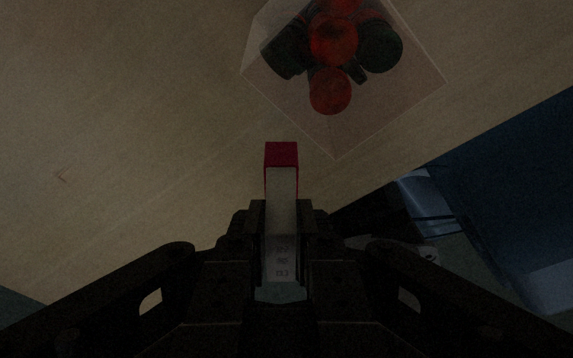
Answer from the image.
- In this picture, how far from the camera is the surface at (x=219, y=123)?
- 33.8 centimeters
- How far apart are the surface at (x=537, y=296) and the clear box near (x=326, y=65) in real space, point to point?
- 49.7 centimeters
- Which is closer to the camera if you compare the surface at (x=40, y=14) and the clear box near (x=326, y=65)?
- the clear box near (x=326, y=65)
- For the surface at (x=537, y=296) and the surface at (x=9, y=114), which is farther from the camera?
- the surface at (x=537, y=296)
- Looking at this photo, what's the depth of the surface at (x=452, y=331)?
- 8.6 centimeters
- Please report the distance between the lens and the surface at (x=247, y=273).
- 8.8 centimeters
